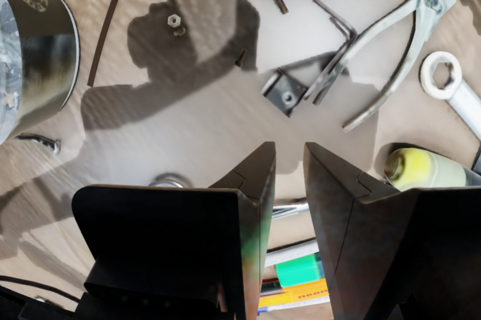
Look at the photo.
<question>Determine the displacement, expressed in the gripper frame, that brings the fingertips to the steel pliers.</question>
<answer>8.8 centimetres right / 6.7 centimetres up / 6.3 centimetres forward</answer>
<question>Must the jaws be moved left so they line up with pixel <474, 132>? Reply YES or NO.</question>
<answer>NO</answer>
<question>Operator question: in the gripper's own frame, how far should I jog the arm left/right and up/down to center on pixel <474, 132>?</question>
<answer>14.8 centimetres right / 1.3 centimetres down</answer>
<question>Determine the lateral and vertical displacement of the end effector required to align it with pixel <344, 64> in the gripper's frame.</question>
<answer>3.5 centimetres right / 2.7 centimetres up</answer>
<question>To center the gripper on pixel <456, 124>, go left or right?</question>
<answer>right</answer>
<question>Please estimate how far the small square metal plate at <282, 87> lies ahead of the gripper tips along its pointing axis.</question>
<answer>roughly 6.3 centimetres</answer>
